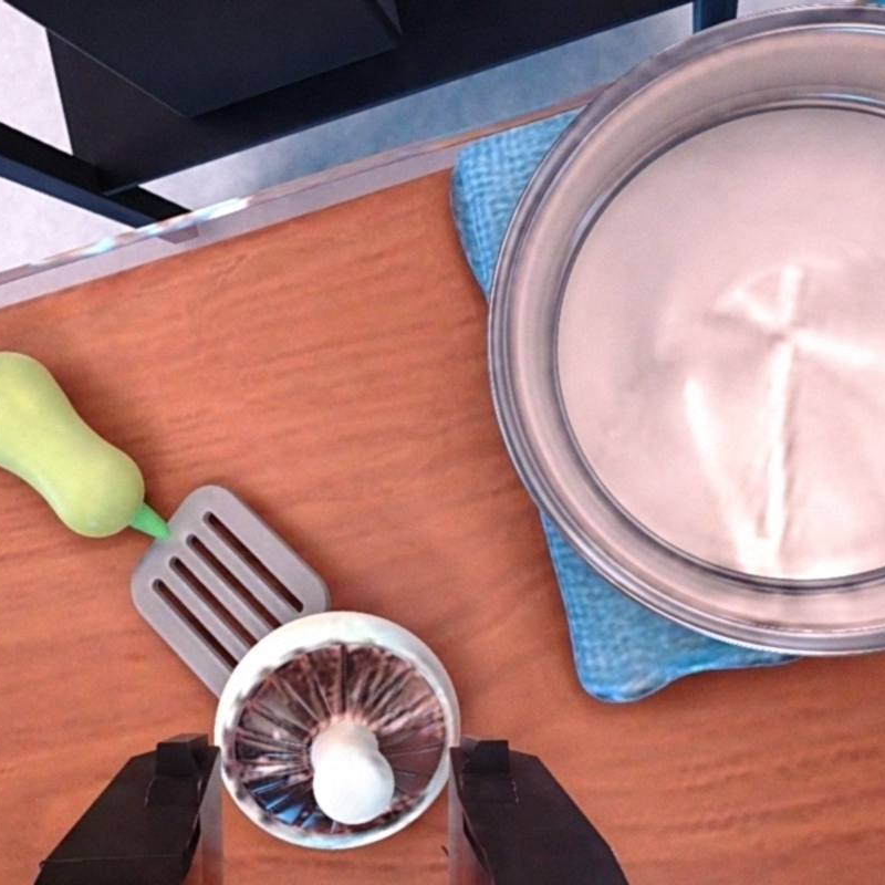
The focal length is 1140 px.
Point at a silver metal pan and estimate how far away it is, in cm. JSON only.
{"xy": [825, 379], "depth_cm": 19.6}
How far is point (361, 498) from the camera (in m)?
0.230
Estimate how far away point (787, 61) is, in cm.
18.2
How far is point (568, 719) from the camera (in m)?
0.219
